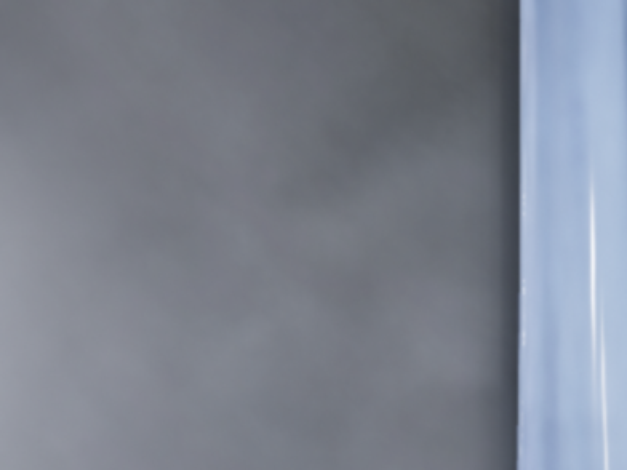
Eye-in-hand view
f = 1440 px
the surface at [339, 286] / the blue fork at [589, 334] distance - 1.3 in
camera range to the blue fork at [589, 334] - 7.7 in
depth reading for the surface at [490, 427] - 7.7 in
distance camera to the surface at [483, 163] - 8.0 in
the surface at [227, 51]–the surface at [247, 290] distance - 1.3 in
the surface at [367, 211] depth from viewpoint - 7.9 in
